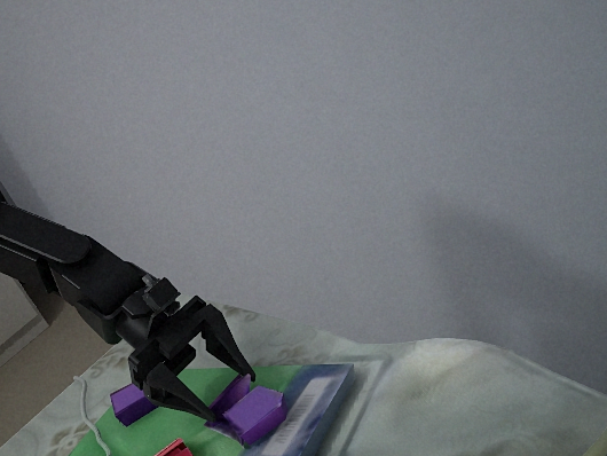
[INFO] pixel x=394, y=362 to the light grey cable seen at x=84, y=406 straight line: 38.9 cm.
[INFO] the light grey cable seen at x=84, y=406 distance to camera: 104.2 cm.
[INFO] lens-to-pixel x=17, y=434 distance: 107.0 cm.
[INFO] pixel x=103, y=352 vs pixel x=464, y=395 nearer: Pixel x=464, y=395.
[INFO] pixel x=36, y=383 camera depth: 266.6 cm.
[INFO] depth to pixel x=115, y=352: 114.2 cm.
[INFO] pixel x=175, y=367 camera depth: 92.3 cm.
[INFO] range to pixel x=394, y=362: 90.9 cm.
